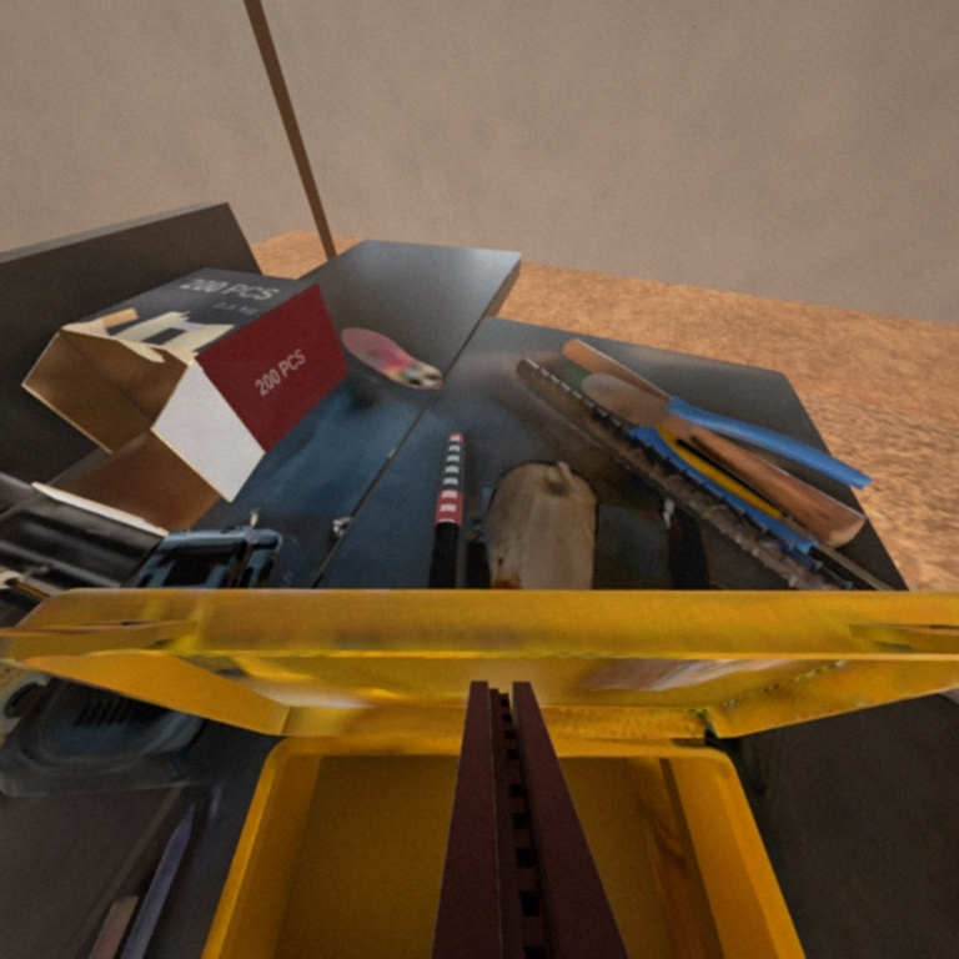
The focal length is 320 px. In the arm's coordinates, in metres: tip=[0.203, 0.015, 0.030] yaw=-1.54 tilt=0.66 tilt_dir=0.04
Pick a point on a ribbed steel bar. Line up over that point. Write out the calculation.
Ribbed steel bar: pixel (797, 571)
Going straight down, the gripper lands at: (492, 736)
Gap right in the image: about 0.186 m
Gap up in the image: about 0.077 m
Image right, in the arm's axes = (cos(yaw), sin(yaw)) = (cos(-1.54), sin(-1.54)) = (0.031, -1.000)
Image up, in the arm's axes = (-sin(yaw), cos(yaw)) = (1.000, 0.031)
Move = gap right * image right + gap up * image up = 0.186 * (0.031, -1.000) + 0.077 * (1.000, 0.031) = (0.083, -0.184) m
Target = tip + move = (0.203, 0.015) + (0.083, -0.184) = (0.286, -0.169) m
Distance to move = sqrt(0.083^2 + (-0.184)^2) = 0.202 m
Lined up before the move (within 0.02 m)? 0.202 >= 0.02, so no
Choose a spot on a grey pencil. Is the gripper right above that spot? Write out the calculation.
Grey pencil: pixel (150, 905)
Going straight down, the gripper lands at: (492, 736)
Gap right in the image: about -0.130 m
Gap up in the image: about -0.049 m
Image right, in the arm's axes = (cos(yaw), sin(yaw)) = (cos(-1.54), sin(-1.54)) = (0.031, -1.000)
Image up, in the arm's axes = (-sin(yaw), cos(yaw)) = (1.000, 0.031)
Move = gap right * image right + gap up * image up = -0.130 * (0.031, -1.000) + (-0.049) * (1.000, 0.031) = (-0.053, 0.128) m
Target = tip + move = (0.203, 0.015) + (-0.053, 0.128) = (0.150, 0.143) m
Distance to move = sqrt((-0.053)^2 + 0.128^2) = 0.139 m
Lined up (within 0.02 m)? 0.139 >= 0.02, so no
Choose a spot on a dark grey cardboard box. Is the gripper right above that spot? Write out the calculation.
Dark grey cardboard box: pixel (227, 393)
Going straight down, the gripper lands at: (492, 736)
Gap right in the image: about -0.193 m
Gap up in the image: about 0.199 m
Image right, in the arm's axes = (cos(yaw), sin(yaw)) = (cos(-1.54), sin(-1.54)) = (0.031, -1.000)
Image up, in the arm's axes = (-sin(yaw), cos(yaw)) = (1.000, 0.031)
Move = gap right * image right + gap up * image up = -0.193 * (0.031, -1.000) + 0.199 * (1.000, 0.031) = (0.193, 0.199) m
Target = tip + move = (0.203, 0.015) + (0.193, 0.199) = (0.396, 0.214) m
Distance to move = sqrt(0.193^2 + 0.199^2) = 0.277 m
Lined up (within 0.02 m)? 0.277 >= 0.02, so no
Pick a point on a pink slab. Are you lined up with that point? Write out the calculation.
Pink slab: pixel (367, 347)
Going straight down, the gripper lands at: (492, 736)
Gap right in the image: about -0.131 m
Gap up in the image: about 0.343 m
Image right, in the arm's axes = (cos(yaw), sin(yaw)) = (cos(-1.54), sin(-1.54)) = (0.031, -1.000)
Image up, in the arm's axes = (-sin(yaw), cos(yaw)) = (1.000, 0.031)
Move = gap right * image right + gap up * image up = -0.131 * (0.031, -1.000) + 0.343 * (1.000, 0.031) = (0.339, 0.142) m
Target = tip + move = (0.203, 0.015) + (0.339, 0.142) = (0.542, 0.157) m
Distance to move = sqrt(0.339^2 + 0.142^2) = 0.368 m
Lined up (within 0.02 m)? 0.368 >= 0.02, so no
